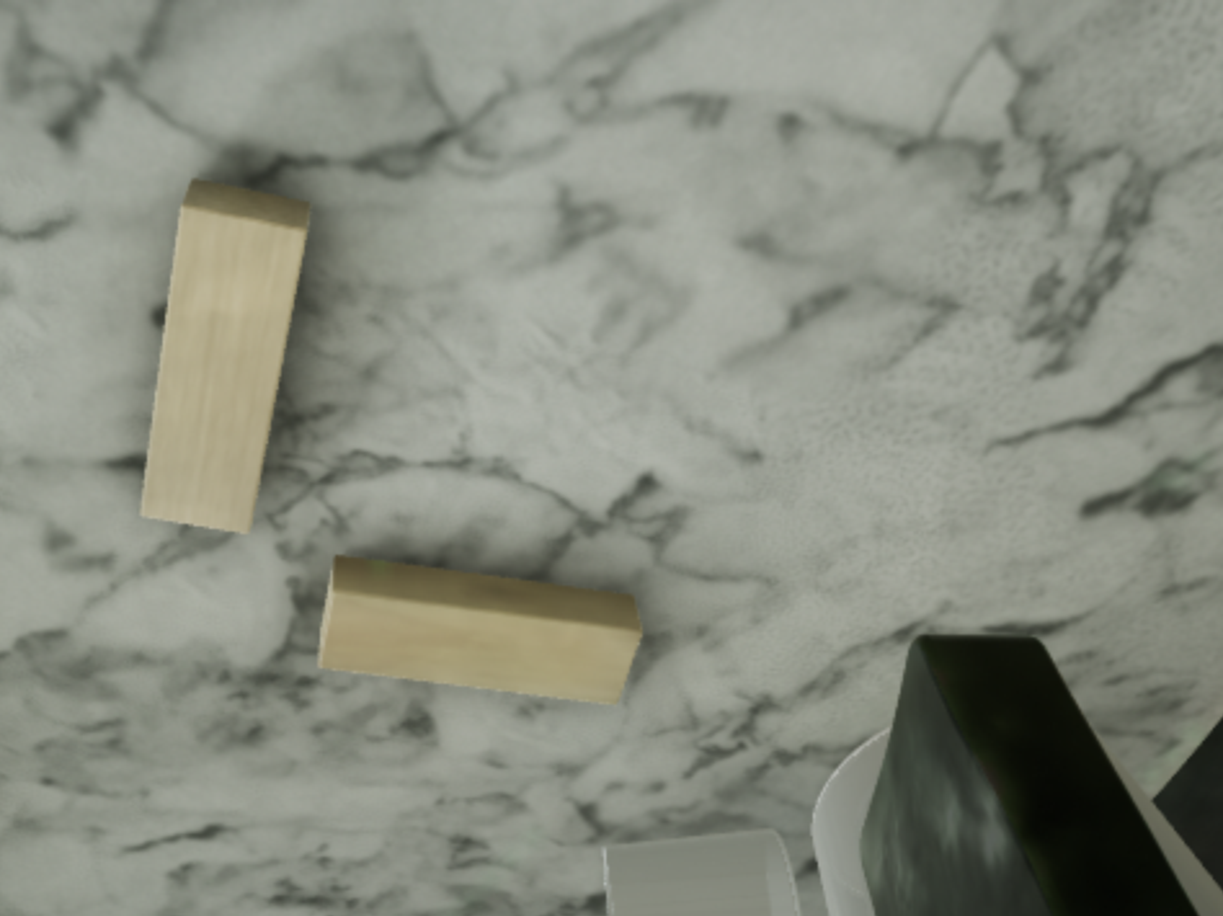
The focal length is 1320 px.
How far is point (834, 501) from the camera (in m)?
0.32
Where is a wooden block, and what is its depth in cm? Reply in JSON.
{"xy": [202, 385], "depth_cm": 27.8}
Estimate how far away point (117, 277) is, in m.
0.28
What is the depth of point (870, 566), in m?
0.33
